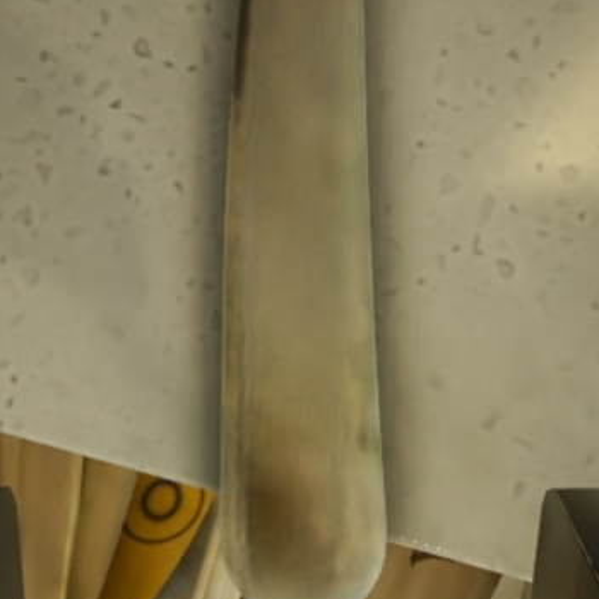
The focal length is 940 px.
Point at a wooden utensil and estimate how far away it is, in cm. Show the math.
Position in the image: (303, 45)
Endpoints: (222, 275), (370, 275)
Apparent size = 370 - 222 = 148 px
Physical size ≈ 2.5 cm
Depth = focal length · physical size / apparent size = 940 · 2.5 / 148 = 15.9 cm
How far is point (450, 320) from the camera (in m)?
0.168
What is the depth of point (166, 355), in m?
0.168
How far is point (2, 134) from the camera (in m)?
0.168
